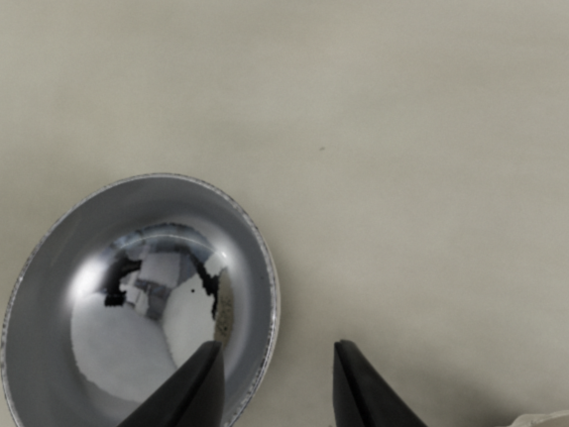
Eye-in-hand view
distance camera to the spot at pixel (265, 46): 26 centimeters.
shallower of the spot at pixel (332, 345) and the spot at pixel (26, 46): The spot at pixel (332, 345).
the spot at pixel (161, 302) range from camera: 18 centimeters.
